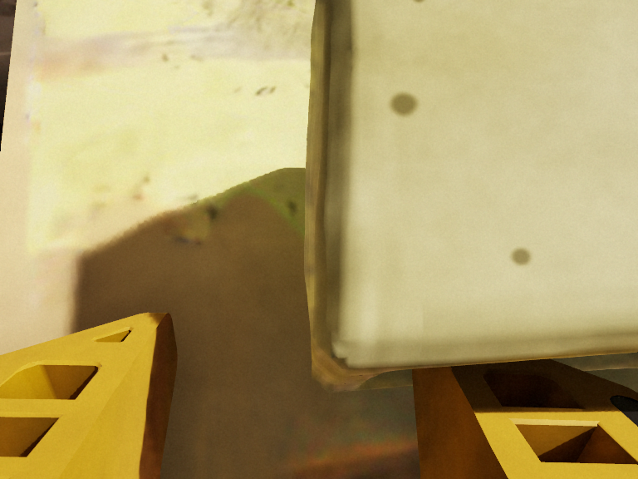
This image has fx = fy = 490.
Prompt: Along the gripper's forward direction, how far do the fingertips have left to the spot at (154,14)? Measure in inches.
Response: 5 inches.

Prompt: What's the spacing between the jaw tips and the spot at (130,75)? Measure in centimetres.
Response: 11 centimetres.

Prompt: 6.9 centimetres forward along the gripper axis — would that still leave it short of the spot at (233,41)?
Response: Yes.

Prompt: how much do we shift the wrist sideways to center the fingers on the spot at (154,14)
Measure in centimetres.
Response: Left: 5 centimetres.

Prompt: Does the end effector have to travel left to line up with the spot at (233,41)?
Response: Yes.

